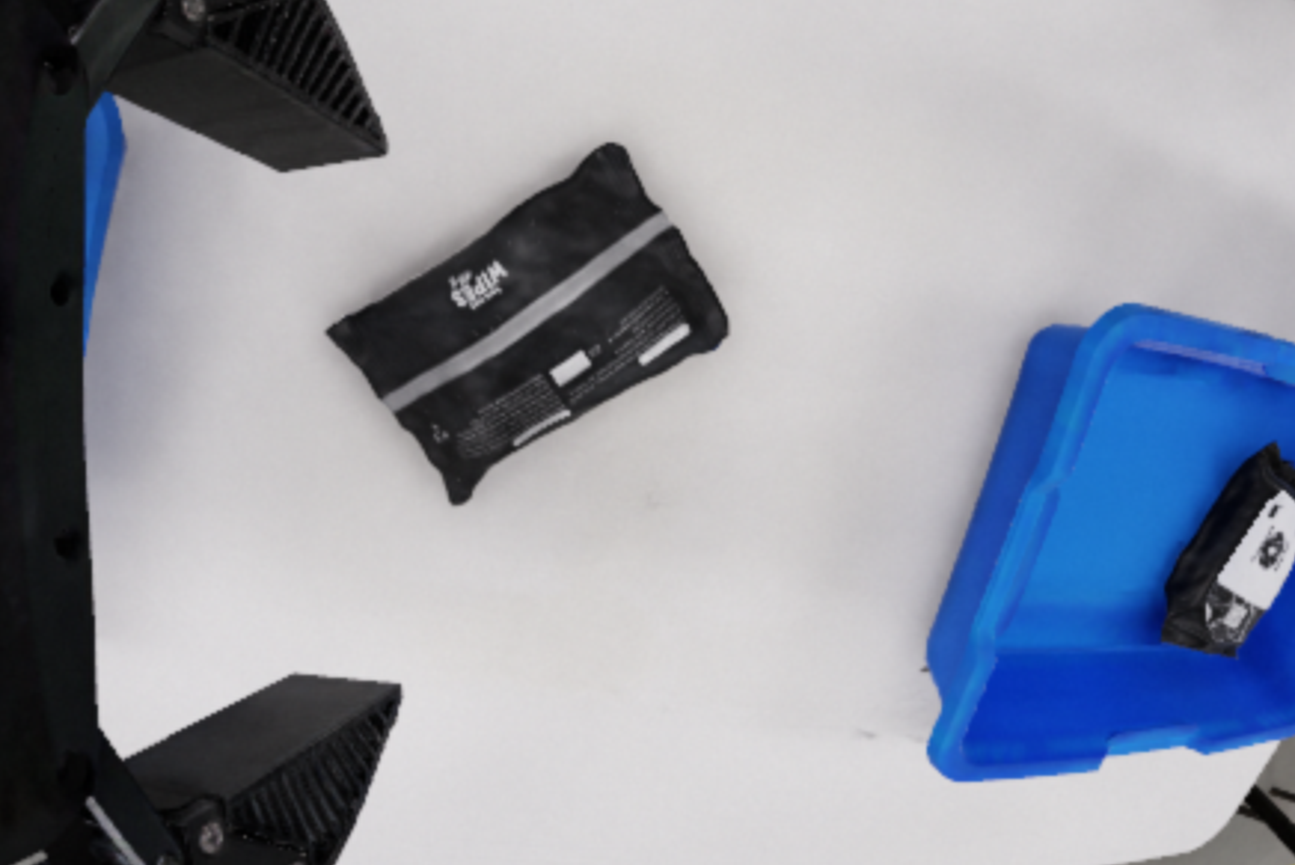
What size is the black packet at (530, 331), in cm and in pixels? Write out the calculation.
Physical size ~ 13.4 cm
Endpoints: (396, 421), (679, 232)
Size in the image = sqrt((679 - 396)**2 + (421 - 232)**2) = 340 px
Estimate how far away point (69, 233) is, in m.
0.070
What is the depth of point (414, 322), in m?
0.319
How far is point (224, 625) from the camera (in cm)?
37.3
